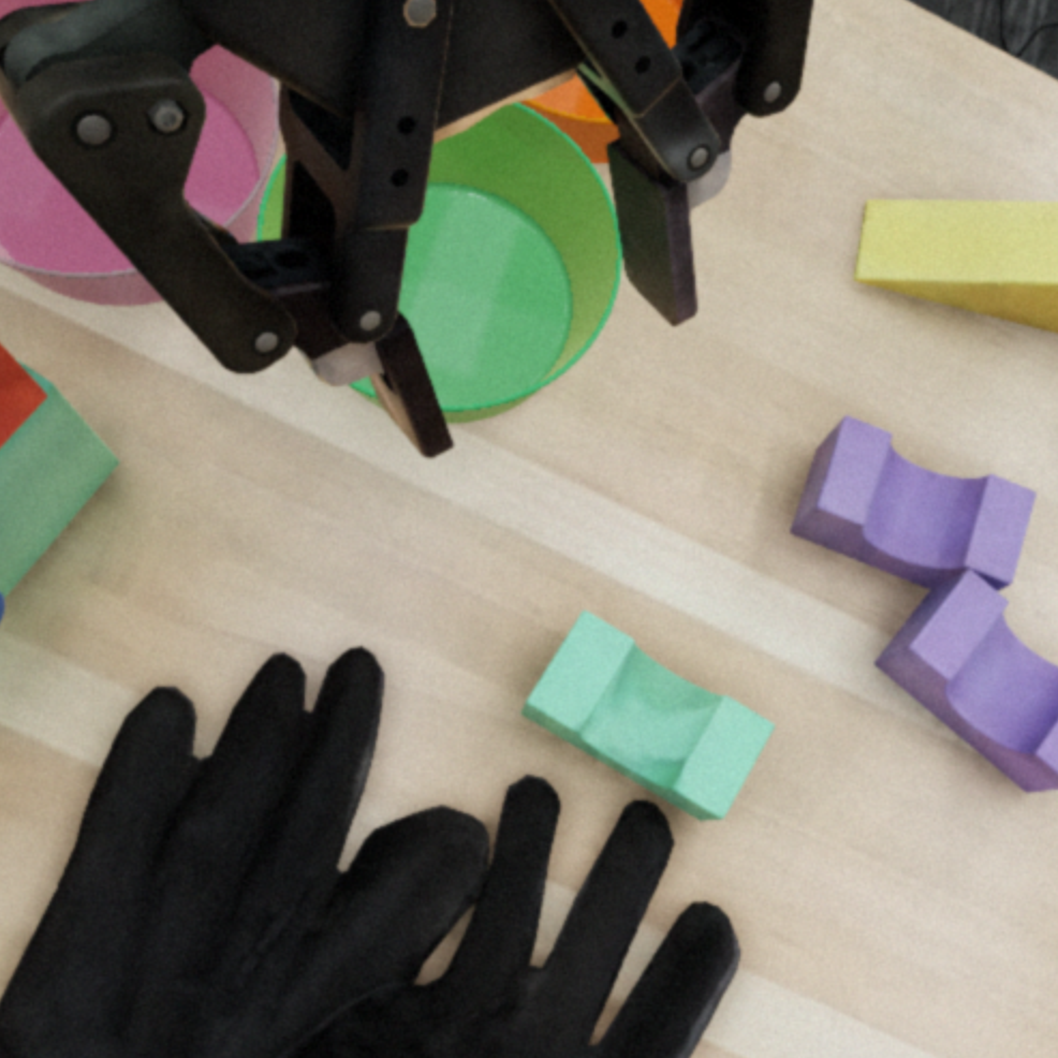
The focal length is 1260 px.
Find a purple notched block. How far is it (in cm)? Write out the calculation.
Location: (917, 503)
Opposite edges: (809, 470), (1018, 554)
Size in pixels = √((1018 − 809)² + (554 − 470)²) = 225 px
Real size ≈ 8.1 cm
Depth = focal length × real size ÷ size in pixels = 1260 × 8.1 ÷ 225 = 45.4 cm
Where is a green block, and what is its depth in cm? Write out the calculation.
Location: (711, 747)
Opposite edges: (551, 661), (746, 778)
Size in pixels = √((746 − 551)² + (778 − 661)²) = 227 px
Real size ≈ 7.4 cm
Depth = focal length × real size ÷ size in pixels = 1260 × 7.4 ÷ 227 = 41.1 cm
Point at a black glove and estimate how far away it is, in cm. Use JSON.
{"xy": [168, 966], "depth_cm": 38.6}
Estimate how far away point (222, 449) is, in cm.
43.9
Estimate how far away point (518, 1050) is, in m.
0.40
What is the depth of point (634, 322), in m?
0.48
